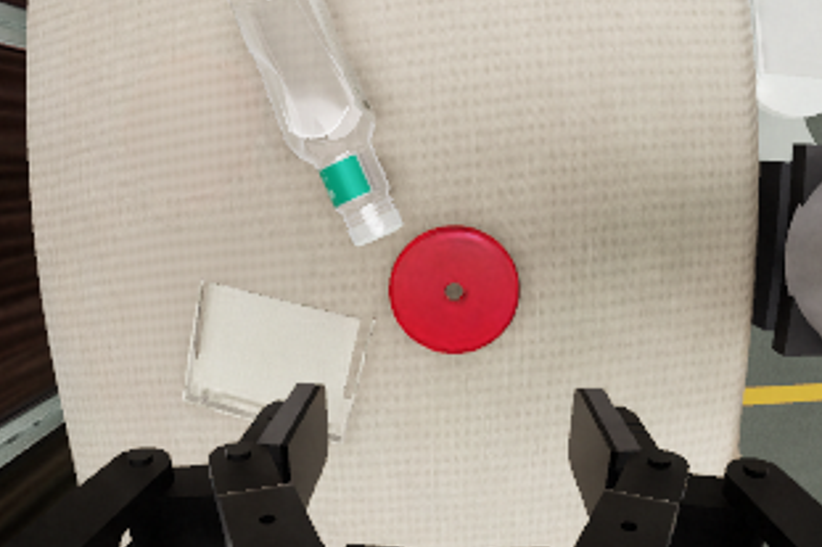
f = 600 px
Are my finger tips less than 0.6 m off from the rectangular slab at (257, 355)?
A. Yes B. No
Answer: A
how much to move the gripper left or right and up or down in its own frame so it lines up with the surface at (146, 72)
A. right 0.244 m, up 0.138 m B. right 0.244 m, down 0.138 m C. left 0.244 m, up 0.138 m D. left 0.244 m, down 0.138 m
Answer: C
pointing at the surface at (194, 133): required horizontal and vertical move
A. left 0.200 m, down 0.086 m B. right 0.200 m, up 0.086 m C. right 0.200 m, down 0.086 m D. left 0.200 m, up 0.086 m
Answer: D
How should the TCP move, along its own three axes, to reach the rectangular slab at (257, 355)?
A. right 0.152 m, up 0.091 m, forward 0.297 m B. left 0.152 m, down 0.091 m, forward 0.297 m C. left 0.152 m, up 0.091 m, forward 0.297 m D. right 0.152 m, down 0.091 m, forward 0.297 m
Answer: B
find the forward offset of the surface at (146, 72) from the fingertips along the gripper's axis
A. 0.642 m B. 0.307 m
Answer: B
